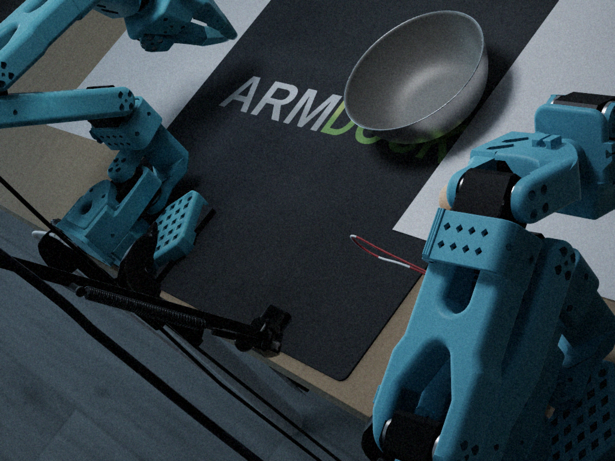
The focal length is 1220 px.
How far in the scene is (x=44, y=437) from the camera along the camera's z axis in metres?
2.200

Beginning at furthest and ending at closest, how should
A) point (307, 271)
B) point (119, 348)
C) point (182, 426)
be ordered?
point (182, 426) → point (307, 271) → point (119, 348)

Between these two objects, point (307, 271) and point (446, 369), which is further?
point (307, 271)

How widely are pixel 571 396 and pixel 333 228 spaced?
294 millimetres

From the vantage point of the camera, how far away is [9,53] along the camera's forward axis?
908 millimetres

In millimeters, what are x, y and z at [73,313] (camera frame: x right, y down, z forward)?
(-116, 41, 604)

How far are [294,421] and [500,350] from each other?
1.267 m

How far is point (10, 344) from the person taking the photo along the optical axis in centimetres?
243.4

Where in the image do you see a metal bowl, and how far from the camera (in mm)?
[396,81], 996 mm

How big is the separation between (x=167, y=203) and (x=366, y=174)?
0.673 feet

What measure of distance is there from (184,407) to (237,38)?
623mm

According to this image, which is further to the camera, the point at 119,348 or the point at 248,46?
the point at 248,46

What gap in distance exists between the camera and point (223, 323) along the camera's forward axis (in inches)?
34.45

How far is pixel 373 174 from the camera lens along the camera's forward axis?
959 mm

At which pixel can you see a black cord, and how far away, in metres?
(155, 379), 0.630 metres

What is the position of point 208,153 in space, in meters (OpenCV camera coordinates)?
(-0.090, -0.069, 1.101)

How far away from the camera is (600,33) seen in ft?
2.995

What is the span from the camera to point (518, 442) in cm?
67.4

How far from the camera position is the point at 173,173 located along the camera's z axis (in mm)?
1056
